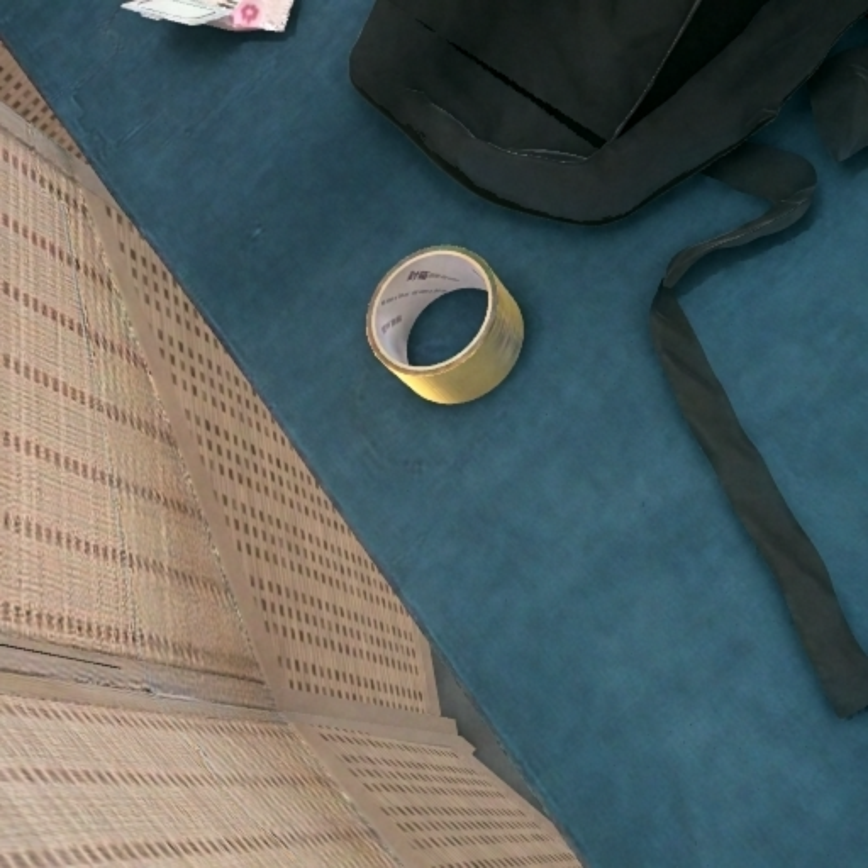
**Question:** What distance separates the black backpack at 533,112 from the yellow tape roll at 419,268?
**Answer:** Roughly 14.0 cm.

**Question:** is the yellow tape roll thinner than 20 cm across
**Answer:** Yes.

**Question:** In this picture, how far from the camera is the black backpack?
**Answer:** Roughly 71.4 cm.

